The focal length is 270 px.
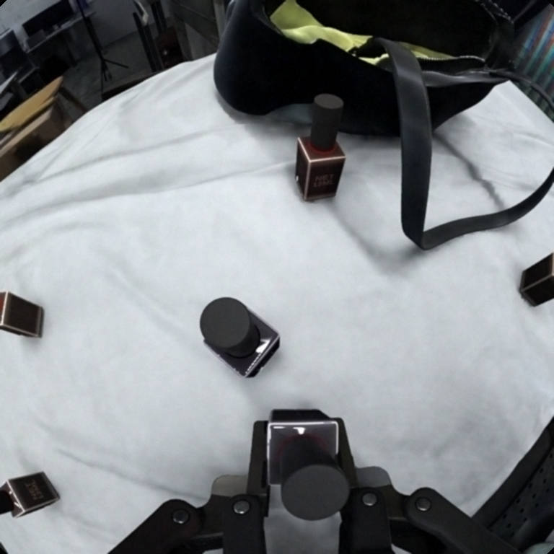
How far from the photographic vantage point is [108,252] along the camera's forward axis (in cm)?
18.3

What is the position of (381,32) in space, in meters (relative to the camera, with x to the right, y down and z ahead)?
(0.143, -0.337, 0.236)

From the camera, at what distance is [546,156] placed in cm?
25.2

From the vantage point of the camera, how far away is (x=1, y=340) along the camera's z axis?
0.499 feet

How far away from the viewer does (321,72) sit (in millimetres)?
151

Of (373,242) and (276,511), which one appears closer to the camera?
(276,511)

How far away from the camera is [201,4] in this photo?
2.146 ft

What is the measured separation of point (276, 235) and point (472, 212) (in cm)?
18.9

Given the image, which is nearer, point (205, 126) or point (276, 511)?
point (276, 511)

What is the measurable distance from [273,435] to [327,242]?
0.135 metres

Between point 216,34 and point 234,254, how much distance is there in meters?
1.072

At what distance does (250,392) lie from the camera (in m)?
0.149

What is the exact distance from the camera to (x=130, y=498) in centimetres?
11.8

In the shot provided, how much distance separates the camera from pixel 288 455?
0.066 metres

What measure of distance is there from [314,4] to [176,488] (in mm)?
477

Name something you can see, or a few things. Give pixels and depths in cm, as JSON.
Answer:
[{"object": "wooden furniture", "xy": [51, 90], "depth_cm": 84.1}, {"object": "nail polish bottle", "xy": [314, 184], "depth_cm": 17.7}]

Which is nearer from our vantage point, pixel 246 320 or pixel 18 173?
pixel 246 320

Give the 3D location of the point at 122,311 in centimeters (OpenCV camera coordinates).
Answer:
(-11.0, 2.4, 16.7)
